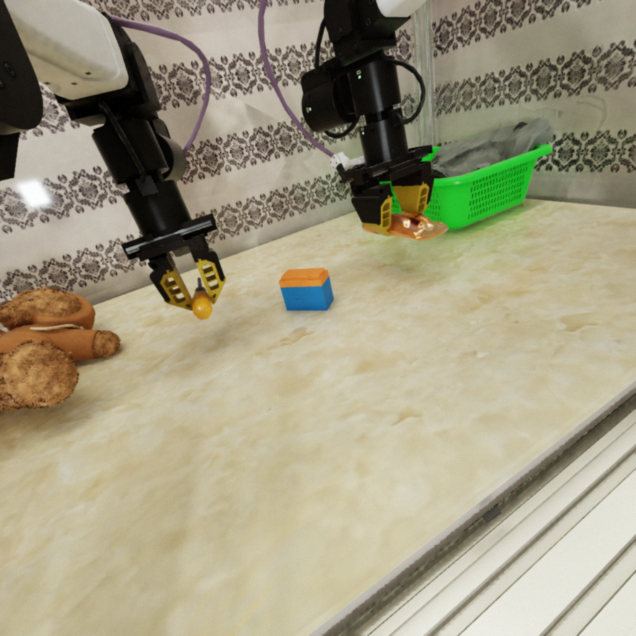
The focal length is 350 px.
The distance between the lens and the brown plush toy at (37, 379) is 0.35 metres.
With the orange-handled screwdriver at (199, 310) set to zero depth, the green plastic basket at (458, 204) sits at 0.22 metres.
Of the two, pixel (609, 164) and the brown shiny snack bag at (410, 221), the farther is pixel (609, 164).
Pixel (208, 568) is at a depth of 0.23 metres.
From the lens, pixel (351, 412) is about 0.32 metres away.
In this image, pixel (197, 299) is behind pixel (386, 405) by roughly 0.08 metres.
Of the two, pixel (379, 131) and pixel (463, 248), the one nearest the camera is pixel (379, 131).
